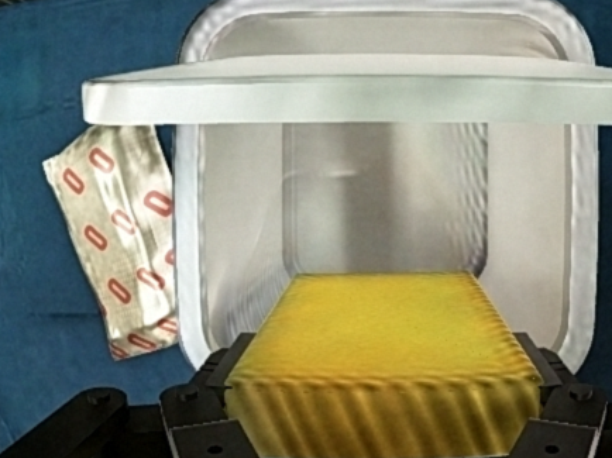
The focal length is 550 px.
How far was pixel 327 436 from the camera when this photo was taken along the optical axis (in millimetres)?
115

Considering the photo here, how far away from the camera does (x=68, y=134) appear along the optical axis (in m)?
0.361

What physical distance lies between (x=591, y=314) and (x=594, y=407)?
0.075 metres

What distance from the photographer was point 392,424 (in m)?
0.113

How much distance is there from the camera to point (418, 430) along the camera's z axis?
0.369ft

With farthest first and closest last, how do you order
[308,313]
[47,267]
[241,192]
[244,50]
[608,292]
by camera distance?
[47,267]
[608,292]
[241,192]
[244,50]
[308,313]

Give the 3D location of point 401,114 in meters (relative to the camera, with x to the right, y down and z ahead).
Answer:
(0.014, -0.017, 0.080)

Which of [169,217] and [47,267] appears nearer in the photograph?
[169,217]

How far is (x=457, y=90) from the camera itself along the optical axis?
7.7cm

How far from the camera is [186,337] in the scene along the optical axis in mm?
178

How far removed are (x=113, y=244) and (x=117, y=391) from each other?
0.250 meters

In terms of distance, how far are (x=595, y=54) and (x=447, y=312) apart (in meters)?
0.247

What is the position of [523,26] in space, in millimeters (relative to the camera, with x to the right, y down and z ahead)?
(79, -75, 180)

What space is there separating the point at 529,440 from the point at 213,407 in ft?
0.198

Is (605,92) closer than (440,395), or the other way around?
(605,92)

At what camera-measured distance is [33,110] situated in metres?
0.364

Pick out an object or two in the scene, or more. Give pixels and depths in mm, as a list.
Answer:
- yellow block [463, 369]: 118 mm

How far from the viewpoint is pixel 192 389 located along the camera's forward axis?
11.0cm
